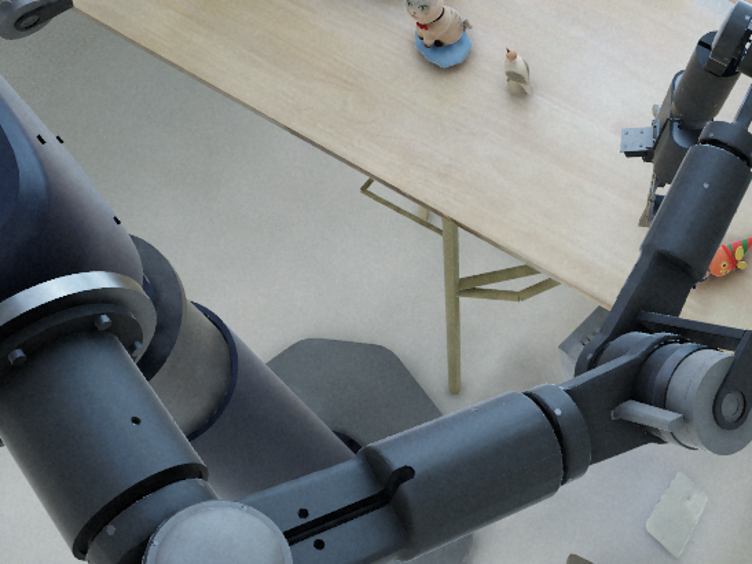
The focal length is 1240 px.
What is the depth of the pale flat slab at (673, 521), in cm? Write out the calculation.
Actual size: about 11.1 cm
Opposite edges: (660, 543), (696, 485)
Apparent size = sqrt((696 - 660)^2 + (543 - 485)^2) = 68 px
Distance from the camera = focal length * actual size / apparent size = 1240 * 11.1 / 68 = 202.4 cm
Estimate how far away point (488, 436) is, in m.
0.84
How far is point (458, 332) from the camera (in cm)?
198.1
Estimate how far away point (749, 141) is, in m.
1.04
